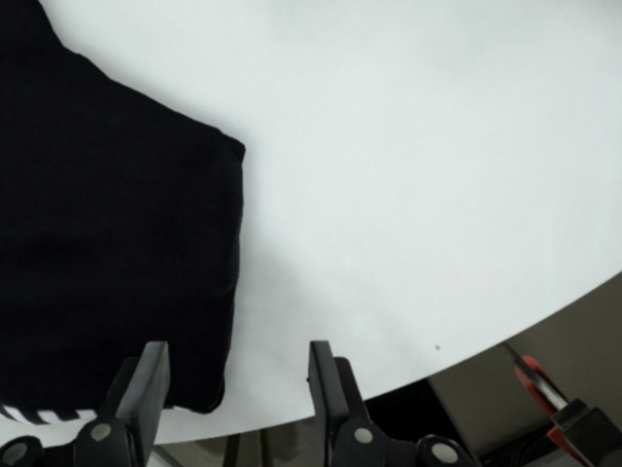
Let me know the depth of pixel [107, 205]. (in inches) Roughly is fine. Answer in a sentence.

The distance from the camera to pixel [107, 205] is 7 in.

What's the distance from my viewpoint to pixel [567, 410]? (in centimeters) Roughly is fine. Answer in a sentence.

Relative to the camera, pixel [567, 410] sits at a depth of 22 cm.

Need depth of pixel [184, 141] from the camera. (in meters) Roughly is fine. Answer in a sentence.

From the viewpoint of this photo, pixel [184, 141] is 0.17 m away.

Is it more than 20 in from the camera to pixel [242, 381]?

No

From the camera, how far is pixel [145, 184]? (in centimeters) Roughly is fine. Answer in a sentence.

The estimated depth of pixel [145, 184] from the camera is 17 cm.

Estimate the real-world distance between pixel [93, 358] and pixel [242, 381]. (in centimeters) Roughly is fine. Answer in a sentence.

The actual distance between pixel [93, 358] and pixel [242, 381] is close to 9 cm.

